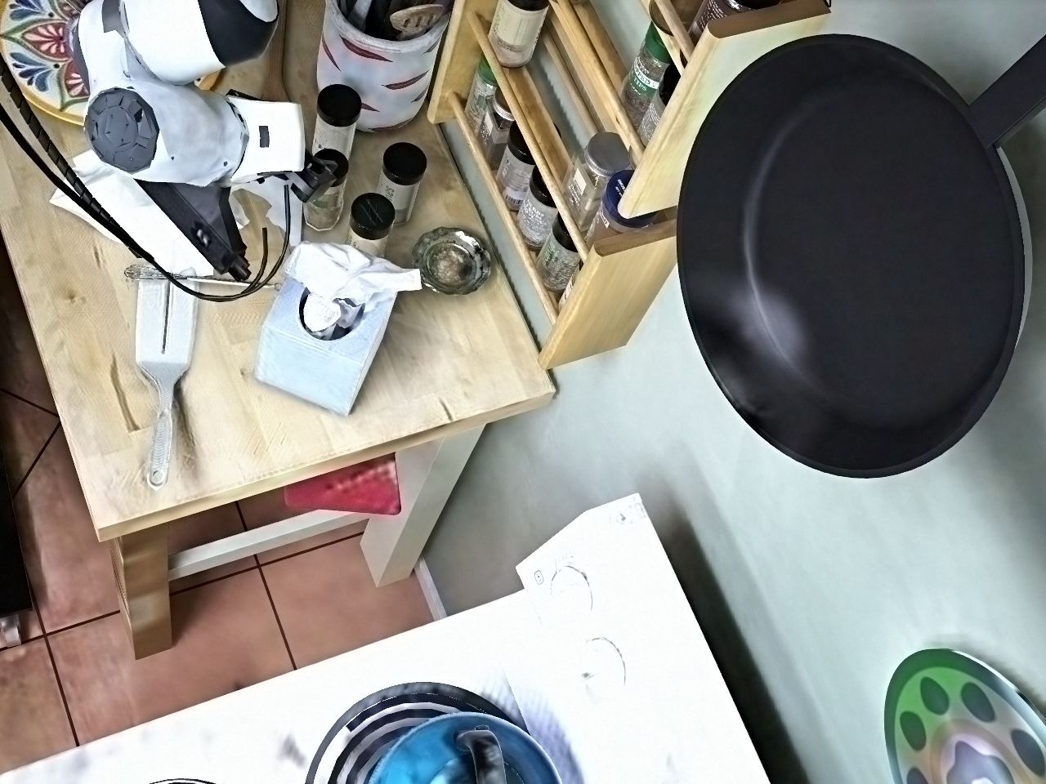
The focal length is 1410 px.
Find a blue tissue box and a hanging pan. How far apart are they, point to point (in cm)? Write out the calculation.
Blue tissue box: pixel (332, 363), depth ≈ 147.0 cm
Hanging pan: pixel (853, 142), depth ≈ 88.3 cm
Gap across the image ≈ 42.5 cm
Depth gap = 147.0 - 88.3 = 58.7 cm
Total distance = sqrt(gap across the image^2 + depth gap^2) = sqrt(42.5^2 + 58.7^2) = 72.5 cm
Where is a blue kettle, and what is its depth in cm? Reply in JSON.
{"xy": [492, 734], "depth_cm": 127.7}
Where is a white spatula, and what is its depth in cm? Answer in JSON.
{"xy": [162, 365], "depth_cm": 153.8}
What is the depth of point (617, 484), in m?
1.580
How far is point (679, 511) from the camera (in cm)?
145.1
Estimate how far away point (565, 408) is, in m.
1.657
